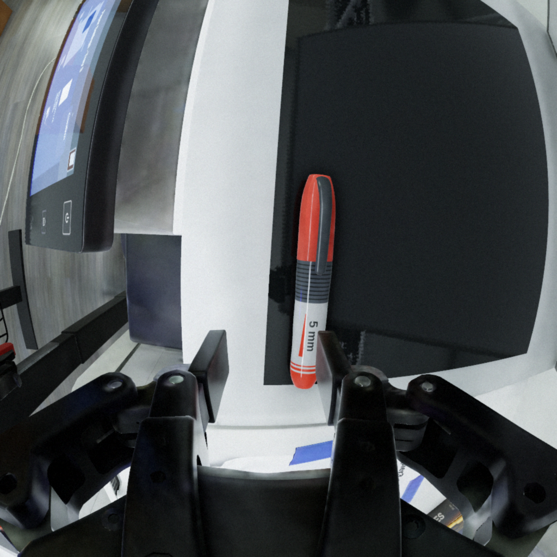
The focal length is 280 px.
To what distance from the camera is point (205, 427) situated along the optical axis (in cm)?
7.9

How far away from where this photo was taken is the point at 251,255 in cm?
17.3

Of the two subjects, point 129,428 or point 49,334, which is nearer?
point 129,428

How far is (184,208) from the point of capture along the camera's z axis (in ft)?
0.531

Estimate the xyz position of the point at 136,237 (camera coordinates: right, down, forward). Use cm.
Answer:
(-18.1, -5.1, 32.3)

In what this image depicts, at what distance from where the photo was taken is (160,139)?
17.4 centimetres

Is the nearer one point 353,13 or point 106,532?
point 106,532

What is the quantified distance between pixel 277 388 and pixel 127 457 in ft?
0.448

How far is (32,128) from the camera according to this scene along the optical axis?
0.898 m

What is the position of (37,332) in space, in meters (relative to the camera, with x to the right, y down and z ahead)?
(-1.254, 0.279, 1.068)

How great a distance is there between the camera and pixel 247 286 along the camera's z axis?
6.93 inches

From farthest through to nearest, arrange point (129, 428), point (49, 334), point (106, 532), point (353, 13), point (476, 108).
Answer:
point (49, 334) > point (476, 108) > point (353, 13) > point (129, 428) > point (106, 532)

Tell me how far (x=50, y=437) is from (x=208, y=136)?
16.9cm

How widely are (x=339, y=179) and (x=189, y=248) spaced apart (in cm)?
10.5

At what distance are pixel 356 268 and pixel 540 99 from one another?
0.347 m

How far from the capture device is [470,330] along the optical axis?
0.210 metres

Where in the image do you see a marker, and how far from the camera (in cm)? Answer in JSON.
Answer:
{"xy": [304, 329], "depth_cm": 17.0}

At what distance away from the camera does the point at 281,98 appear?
6.17 inches
